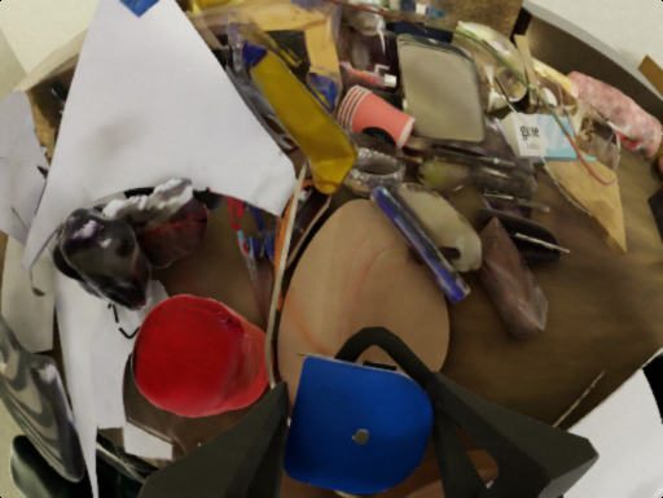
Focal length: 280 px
Q1. How far does the large white paper offcut seen at 130,91 lie from the point of view of this shot? Measure in centimetres.
A1. 18.9

Q2. does the small white paper offcut seen at 161,451 sit closer to the lens than the blue d-shaped case seen at 332,427 does
A2. no

Q3. what is distance of the surface at 40,248 to the camera
Measure in centimetres.
A3. 19.0

Q4. If you measured straight from the large white paper offcut seen at 130,91 to the small white paper offcut seen at 161,451 with a ruler, what would you get? Measure in centimetres.
A4. 32.6

Q5. depth check: the yellow packet seen at 328,167 beyond the surface at 213,358?
A5. yes

